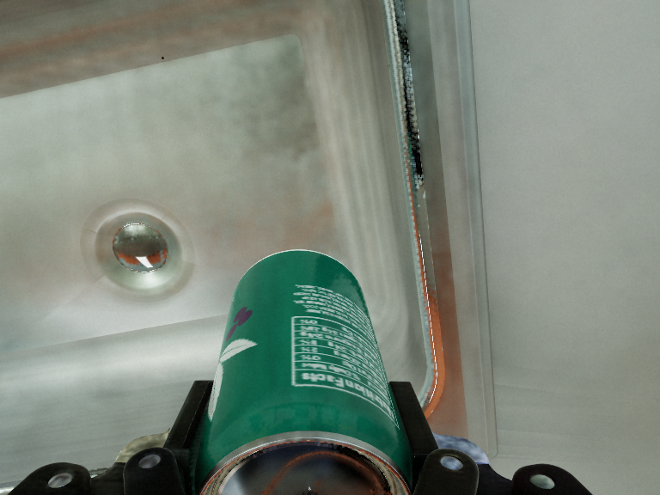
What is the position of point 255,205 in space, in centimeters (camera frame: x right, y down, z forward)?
(-5.7, -3.2, 37.7)

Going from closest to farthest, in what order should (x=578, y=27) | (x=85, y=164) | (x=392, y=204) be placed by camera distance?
(x=578, y=27) < (x=392, y=204) < (x=85, y=164)

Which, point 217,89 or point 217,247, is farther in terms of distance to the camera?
point 217,247

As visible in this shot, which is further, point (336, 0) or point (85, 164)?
point (85, 164)

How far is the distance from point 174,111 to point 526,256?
251 millimetres

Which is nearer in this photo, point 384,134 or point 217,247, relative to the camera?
point 384,134

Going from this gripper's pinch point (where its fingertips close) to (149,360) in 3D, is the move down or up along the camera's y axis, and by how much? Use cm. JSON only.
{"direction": "down", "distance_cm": 4.7}

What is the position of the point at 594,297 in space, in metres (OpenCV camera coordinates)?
(0.151, 0.029, 0.290)

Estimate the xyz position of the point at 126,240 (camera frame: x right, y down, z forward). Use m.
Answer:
(-0.165, -0.006, 0.393)

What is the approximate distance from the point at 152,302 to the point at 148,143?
0.136 metres

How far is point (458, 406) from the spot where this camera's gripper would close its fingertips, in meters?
0.185

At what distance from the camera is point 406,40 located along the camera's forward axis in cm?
22.8

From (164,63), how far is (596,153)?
272mm

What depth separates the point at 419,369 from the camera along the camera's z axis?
33.3 cm

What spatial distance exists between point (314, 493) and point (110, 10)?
30.8 cm

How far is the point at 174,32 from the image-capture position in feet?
1.058

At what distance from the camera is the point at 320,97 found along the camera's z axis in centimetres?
34.5

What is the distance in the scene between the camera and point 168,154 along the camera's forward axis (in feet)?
1.179

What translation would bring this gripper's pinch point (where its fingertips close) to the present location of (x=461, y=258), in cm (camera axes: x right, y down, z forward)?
(8.1, -4.5, 11.0)

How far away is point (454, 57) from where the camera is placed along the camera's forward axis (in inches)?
9.09

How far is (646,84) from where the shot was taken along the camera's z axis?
0.242 metres

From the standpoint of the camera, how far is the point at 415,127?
0.802 feet

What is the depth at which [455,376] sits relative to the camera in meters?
0.308

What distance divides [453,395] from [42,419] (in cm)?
33.2

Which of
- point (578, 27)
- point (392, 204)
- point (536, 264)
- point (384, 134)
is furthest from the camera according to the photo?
point (392, 204)

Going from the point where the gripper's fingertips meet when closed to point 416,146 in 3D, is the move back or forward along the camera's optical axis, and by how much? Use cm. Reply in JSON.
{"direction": "forward", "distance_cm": 8.4}

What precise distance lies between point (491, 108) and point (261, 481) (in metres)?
0.201
